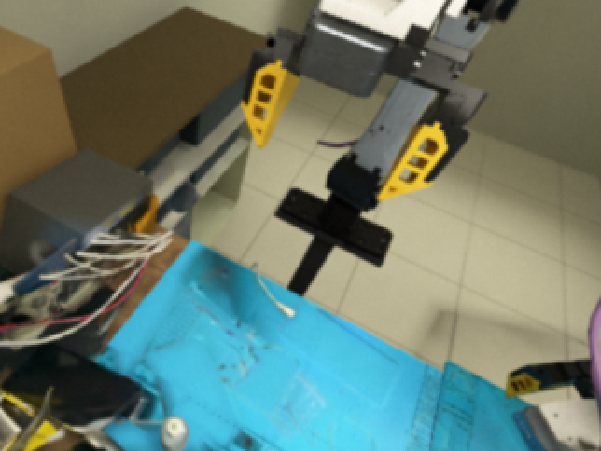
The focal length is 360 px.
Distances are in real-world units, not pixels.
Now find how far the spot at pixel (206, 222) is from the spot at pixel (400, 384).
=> ~126cm
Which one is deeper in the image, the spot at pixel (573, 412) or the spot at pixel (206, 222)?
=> the spot at pixel (206, 222)
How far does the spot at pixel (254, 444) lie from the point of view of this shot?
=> ~41cm
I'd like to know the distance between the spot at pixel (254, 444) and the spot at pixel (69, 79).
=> ~94cm
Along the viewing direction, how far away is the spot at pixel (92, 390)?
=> ~37cm
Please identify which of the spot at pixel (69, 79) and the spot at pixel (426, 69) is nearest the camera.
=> the spot at pixel (426, 69)
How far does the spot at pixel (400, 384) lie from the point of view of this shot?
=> ~53cm
